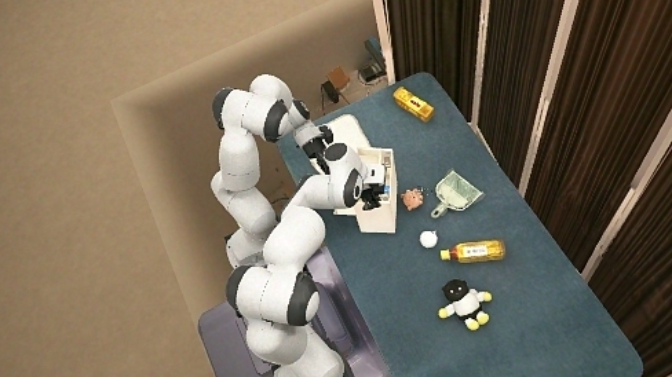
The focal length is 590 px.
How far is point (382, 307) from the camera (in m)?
1.99
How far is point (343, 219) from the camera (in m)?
2.17
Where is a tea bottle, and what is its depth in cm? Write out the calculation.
Pixel: (467, 252)
Edge pixels: (449, 254), (505, 249)
Apparent span = sqrt((505 - 449)**2 + (254 - 249)**2) = 56 px
Actual span ~ 18.9 cm
Distance from the camera = focal length * actual span / apparent span = 590 * 18.9 / 56 = 199.1 cm
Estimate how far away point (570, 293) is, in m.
1.97
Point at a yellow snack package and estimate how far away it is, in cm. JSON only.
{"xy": [422, 110], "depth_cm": 233.9}
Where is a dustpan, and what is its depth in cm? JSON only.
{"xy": [450, 189], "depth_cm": 218.0}
